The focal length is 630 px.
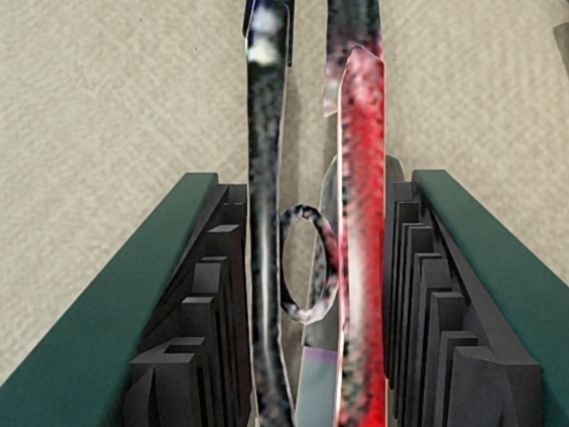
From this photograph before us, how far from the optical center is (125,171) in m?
0.138

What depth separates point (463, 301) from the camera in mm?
45

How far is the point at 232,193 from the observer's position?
71 mm

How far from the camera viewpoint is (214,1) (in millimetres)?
144

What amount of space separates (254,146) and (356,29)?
0.089 feet

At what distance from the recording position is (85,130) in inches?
5.53

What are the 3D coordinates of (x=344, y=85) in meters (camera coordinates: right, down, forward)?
(0.009, -0.018, 0.093)

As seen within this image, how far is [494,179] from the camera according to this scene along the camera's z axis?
13.2cm

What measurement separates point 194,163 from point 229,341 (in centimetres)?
8.7

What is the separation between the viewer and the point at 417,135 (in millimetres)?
135

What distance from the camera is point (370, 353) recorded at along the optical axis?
0.079 metres

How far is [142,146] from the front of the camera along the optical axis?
0.139 m

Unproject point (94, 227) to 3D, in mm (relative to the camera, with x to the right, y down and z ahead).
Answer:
(-40, 3, 136)

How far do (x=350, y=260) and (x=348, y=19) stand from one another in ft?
0.134

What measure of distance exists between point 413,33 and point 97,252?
0.271ft

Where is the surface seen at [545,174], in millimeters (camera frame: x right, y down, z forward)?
(55, -8, 132)
